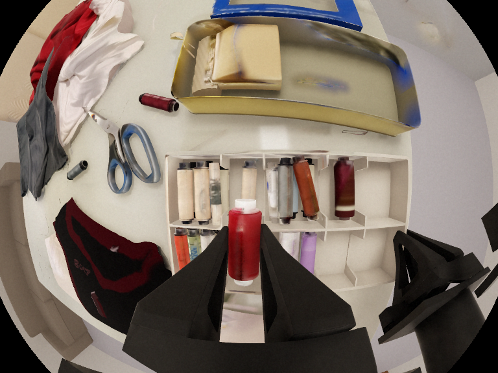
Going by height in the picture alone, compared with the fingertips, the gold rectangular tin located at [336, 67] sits higher.
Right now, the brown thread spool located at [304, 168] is 8.0 centimeters from the gripper tips.
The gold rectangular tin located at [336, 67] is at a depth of 17.7 centimeters.
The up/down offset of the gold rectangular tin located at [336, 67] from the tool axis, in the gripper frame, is 11.6 centimeters up.
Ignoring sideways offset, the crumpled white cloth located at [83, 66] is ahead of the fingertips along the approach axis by 14.0 centimeters.
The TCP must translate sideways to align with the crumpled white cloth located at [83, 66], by 24.1 centimeters to the left.
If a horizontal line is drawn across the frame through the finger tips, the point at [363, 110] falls above it.
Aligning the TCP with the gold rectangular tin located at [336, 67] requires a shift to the right.
